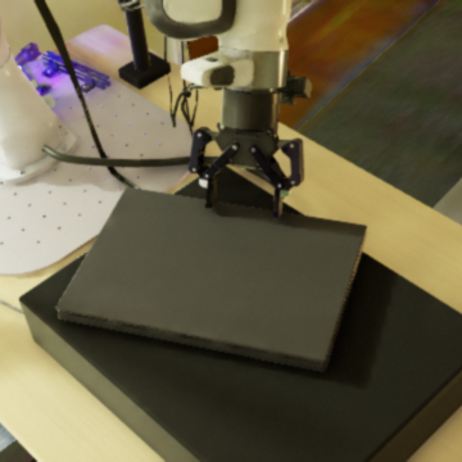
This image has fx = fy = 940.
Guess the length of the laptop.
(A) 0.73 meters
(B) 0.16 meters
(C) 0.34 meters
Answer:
C
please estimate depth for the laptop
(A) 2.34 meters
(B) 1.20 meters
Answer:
B
